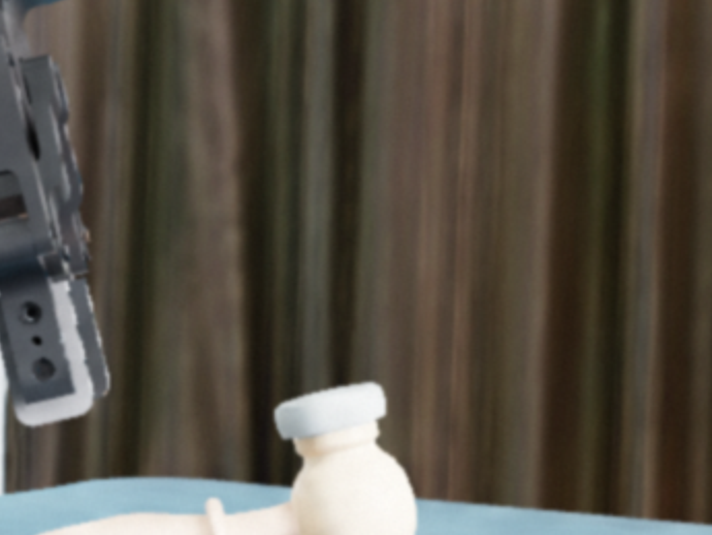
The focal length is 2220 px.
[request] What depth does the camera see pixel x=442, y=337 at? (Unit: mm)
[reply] 1095 mm.
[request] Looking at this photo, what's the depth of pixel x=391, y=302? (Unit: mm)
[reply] 1101 mm.
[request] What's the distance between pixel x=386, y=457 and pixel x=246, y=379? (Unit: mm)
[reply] 466 mm.
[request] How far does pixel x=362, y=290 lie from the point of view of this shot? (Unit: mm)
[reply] 1103 mm.
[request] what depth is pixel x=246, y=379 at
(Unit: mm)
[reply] 1118 mm.
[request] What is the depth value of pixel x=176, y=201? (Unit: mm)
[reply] 1125 mm.
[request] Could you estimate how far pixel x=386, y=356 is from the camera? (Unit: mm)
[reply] 1102 mm.
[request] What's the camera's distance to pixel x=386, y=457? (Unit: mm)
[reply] 657 mm.
